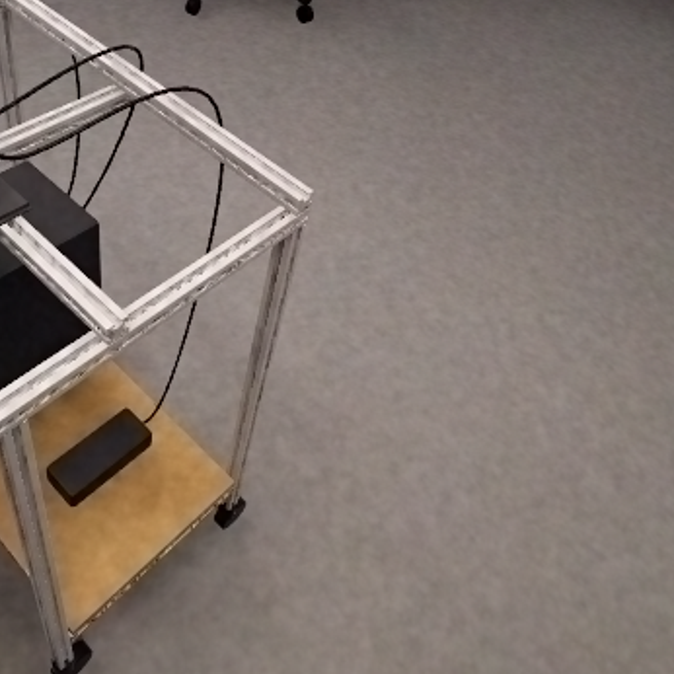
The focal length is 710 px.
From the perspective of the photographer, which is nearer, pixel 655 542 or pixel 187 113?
pixel 187 113

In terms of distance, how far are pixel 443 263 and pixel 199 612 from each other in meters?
0.915

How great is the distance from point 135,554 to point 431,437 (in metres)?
0.609

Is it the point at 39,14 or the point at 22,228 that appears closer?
the point at 22,228

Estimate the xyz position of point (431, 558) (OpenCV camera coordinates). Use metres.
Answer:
(0.145, 0.346, 1.217)

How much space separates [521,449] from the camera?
1.384 metres

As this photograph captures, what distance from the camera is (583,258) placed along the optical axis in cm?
175.8

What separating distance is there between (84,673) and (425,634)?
0.494 metres

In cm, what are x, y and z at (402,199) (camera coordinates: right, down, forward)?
(15.9, -34.6, 175.5)

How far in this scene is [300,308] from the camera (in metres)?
1.472

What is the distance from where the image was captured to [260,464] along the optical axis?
1.243 m

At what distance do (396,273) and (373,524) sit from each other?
1.912 feet

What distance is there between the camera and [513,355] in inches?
59.84

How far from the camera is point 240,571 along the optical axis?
113.0 cm

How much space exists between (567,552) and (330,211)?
85.5cm

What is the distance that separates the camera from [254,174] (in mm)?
628

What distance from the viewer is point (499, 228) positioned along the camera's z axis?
1.762 metres

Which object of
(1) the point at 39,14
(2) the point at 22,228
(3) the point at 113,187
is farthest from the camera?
(3) the point at 113,187

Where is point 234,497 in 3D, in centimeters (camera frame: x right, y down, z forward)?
(-15.8, 23.7, 109.6)

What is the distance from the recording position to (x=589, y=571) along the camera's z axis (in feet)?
4.163

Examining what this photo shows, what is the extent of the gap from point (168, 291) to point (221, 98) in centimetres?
146.5

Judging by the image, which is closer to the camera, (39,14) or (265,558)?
(39,14)

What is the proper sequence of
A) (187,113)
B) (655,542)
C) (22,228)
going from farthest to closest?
(655,542)
(187,113)
(22,228)
